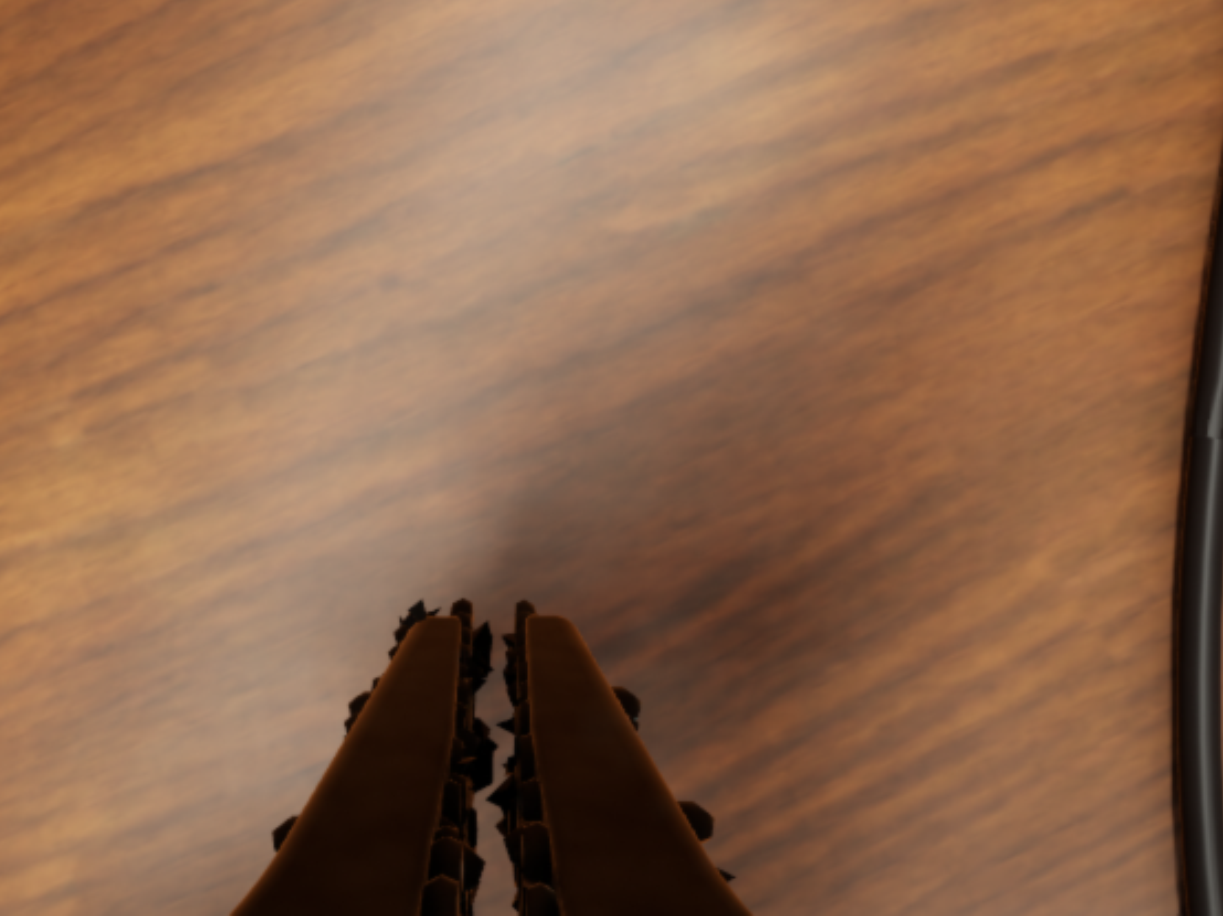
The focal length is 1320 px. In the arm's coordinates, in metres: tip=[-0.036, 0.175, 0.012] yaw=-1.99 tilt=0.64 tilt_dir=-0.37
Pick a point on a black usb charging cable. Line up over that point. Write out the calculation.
Black usb charging cable: at (1219, 314)
Going straight down, the gripper lands at: (512, 605)
Gap right in the picture ~ 0.078 m
Gap up in the picture ~ 0.031 m
Picture right, in the arm's axes = (cos(yaw), sin(yaw)) = (cos(-1.99), sin(-1.99)) = (-0.407, -0.913)
Picture up, in the arm's axes = (-sin(yaw), cos(yaw)) = (0.913, -0.407)
Move = gap right * picture right + gap up * picture up = 0.078 * (-0.407, -0.913) + 0.031 * (0.913, -0.407) = (-0.003, -0.084) m
Target = tip + move = (-0.036, 0.175) + (-0.003, -0.084) = (-0.039, 0.091) m
Distance to move = sqrt((-0.003)**2 + (-0.084)**2) = 0.084 m
Lined up to begin with (within 0.02 m)? 0.084 >= 0.02, so no
